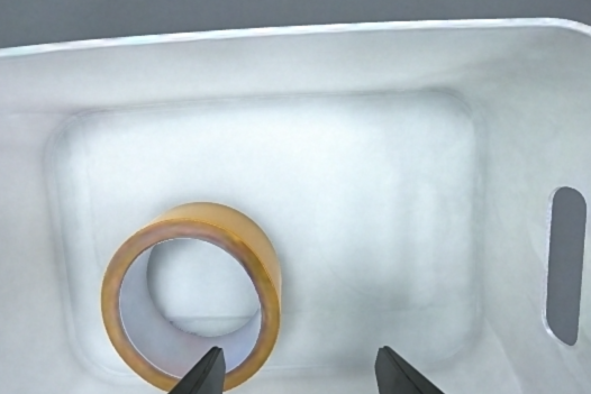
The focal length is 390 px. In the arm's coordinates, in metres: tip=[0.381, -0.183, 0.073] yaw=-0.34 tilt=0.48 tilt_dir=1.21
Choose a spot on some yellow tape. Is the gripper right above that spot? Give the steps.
Yellow tape: pixel (161, 345)
Where the gripper would land: (292, 232)
Gap right in the picture ≈ -0.075 m
Gap up in the picture ≈ -0.058 m
Picture right, in the arm's axes = (cos(yaw), sin(yaw)) = (cos(-0.34), sin(-0.34)) = (0.943, -0.333)
Picture up, in the arm's axes = (-sin(yaw), cos(yaw)) = (0.333, 0.943)
Move = gap right · picture right + gap up · picture up = -0.075 · (0.943, -0.333) + (-0.058) · (0.333, 0.943) = (-0.090, -0.030) m
Target = tip + move = (0.381, -0.183) + (-0.090, -0.030) = (0.291, -0.213) m
Distance to move = √((-0.090)² + (-0.030)²) = 0.095 m
Lined up (within 0.02 m)? 0.095 ≥ 0.02, so no
